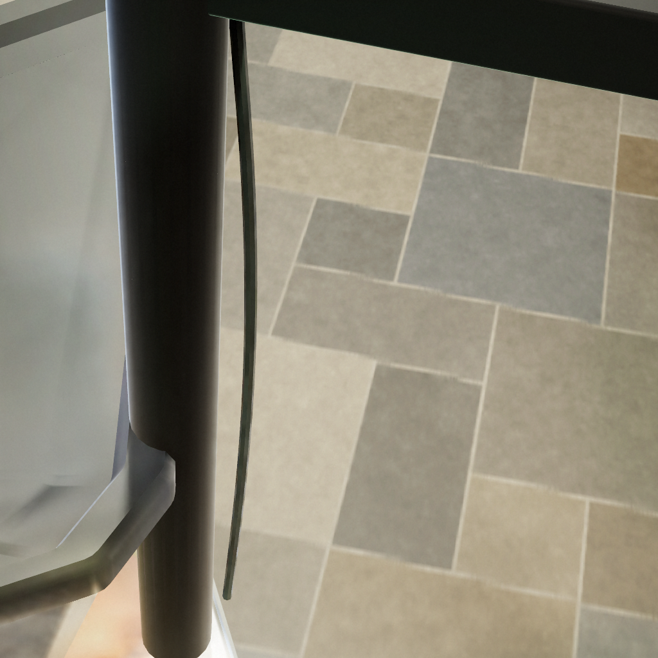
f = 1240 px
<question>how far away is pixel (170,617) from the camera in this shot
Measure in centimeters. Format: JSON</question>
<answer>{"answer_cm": 55.8}</answer>
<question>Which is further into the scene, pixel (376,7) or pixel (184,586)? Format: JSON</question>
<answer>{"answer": "pixel (184,586)"}</answer>
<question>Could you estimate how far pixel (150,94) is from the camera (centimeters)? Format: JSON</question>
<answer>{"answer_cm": 34.3}</answer>
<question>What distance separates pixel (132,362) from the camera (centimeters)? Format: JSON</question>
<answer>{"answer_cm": 43.7}</answer>
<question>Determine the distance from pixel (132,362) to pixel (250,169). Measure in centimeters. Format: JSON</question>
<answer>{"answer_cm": 8.9}</answer>
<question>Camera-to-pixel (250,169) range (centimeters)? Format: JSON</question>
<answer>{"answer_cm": 39.1}</answer>
